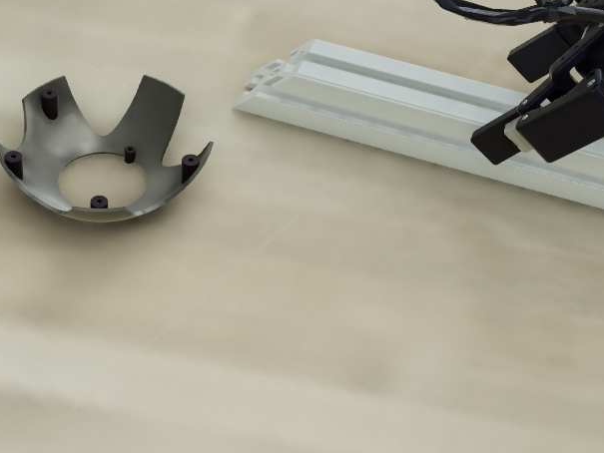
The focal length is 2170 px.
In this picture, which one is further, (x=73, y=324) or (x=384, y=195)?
(x=384, y=195)

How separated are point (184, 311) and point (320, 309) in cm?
7.1

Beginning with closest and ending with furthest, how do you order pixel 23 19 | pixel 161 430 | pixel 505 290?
pixel 161 430, pixel 505 290, pixel 23 19

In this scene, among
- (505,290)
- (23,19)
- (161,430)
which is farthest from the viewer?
(23,19)

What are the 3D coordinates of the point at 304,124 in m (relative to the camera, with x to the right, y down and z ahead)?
(0.002, -0.058, 1.235)

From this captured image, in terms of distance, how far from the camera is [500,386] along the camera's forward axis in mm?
1101

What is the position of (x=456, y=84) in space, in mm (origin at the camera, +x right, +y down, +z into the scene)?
(87, -80, 1217)

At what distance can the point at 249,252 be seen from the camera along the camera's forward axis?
1.160 metres

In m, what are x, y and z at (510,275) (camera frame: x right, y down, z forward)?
(0.111, 0.026, 1.161)

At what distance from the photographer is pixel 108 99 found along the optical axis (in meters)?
1.246

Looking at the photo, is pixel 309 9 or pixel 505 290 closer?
pixel 505 290

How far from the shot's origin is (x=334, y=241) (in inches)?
46.10

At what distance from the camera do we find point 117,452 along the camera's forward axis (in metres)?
1.051

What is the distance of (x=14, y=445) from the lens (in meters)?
1.050

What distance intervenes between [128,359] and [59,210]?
3.95 inches

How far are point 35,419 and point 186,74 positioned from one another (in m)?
0.282

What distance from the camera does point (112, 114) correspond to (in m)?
1.237

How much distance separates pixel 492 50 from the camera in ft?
4.275

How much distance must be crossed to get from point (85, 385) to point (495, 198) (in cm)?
26.6

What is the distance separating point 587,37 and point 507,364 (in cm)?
17.7

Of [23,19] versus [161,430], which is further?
[23,19]

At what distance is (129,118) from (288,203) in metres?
0.103

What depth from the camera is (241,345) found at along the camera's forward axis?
3.640ft
